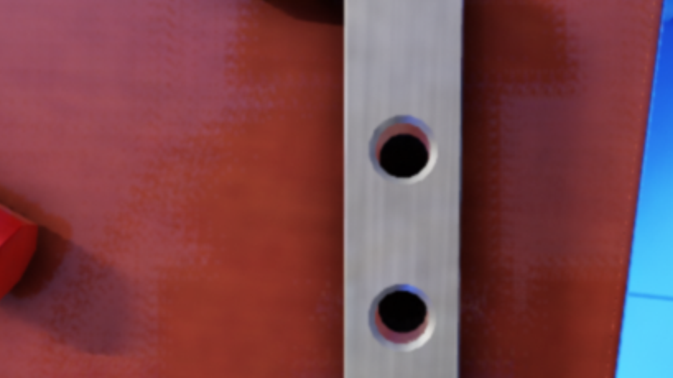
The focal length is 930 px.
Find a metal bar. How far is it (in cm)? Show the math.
Location: (389, 224)
Opposite edges: (344, 248), (460, 248)
Apparent size = 460 - 344 = 116 px
Actual size ≈ 1.4 cm
Depth = focal length · actual size / apparent size = 930 · 1.4 / 116 = 11.2 cm
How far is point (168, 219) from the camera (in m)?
0.126
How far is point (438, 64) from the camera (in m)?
0.110
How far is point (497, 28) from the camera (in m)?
0.124
